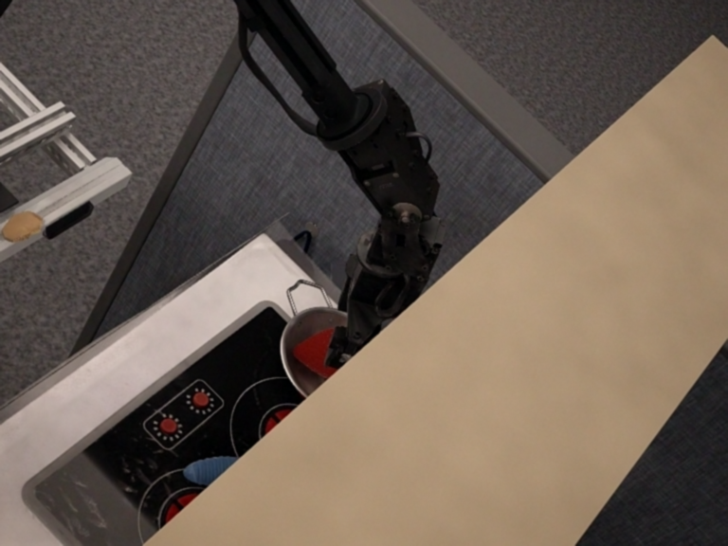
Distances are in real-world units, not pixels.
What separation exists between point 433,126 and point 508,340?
20.43 inches

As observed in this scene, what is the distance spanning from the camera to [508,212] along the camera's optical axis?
1032 mm

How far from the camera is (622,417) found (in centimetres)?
54.2

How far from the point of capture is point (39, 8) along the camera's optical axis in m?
2.012

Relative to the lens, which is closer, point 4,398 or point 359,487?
point 359,487

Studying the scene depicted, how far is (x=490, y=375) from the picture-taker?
0.522 m

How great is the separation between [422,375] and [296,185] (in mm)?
671

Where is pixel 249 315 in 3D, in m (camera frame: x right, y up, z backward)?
(-0.093, -0.034, -1.032)

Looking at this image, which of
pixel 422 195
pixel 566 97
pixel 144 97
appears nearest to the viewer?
pixel 422 195

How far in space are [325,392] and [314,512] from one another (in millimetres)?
50

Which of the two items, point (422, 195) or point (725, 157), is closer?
point (725, 157)

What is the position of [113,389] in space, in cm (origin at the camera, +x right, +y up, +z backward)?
(-18.7, -8.7, -94.4)

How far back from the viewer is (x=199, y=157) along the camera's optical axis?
122.0 centimetres

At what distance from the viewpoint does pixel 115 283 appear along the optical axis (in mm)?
1399

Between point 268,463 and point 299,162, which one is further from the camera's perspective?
point 299,162

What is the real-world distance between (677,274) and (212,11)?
168.7 cm

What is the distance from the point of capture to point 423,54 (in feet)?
3.299

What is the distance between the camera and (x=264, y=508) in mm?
442

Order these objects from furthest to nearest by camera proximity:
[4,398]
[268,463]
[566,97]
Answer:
[566,97]
[4,398]
[268,463]

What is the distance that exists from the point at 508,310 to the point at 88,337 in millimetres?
1013

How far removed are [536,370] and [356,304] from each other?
38.9cm

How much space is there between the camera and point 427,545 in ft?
1.517

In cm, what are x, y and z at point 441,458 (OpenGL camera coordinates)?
(3.0, -7.1, -48.7)
